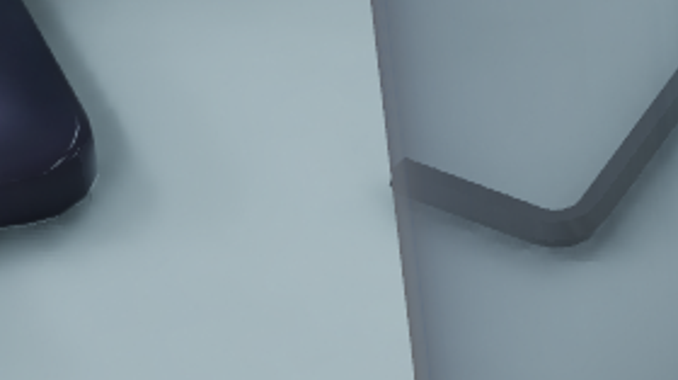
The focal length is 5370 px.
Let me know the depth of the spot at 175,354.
24.8 in
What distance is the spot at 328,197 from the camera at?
25.6 in
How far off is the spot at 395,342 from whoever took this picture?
24.7 in
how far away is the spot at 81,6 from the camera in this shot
27.0 in
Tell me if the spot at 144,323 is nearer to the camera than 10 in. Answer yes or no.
no
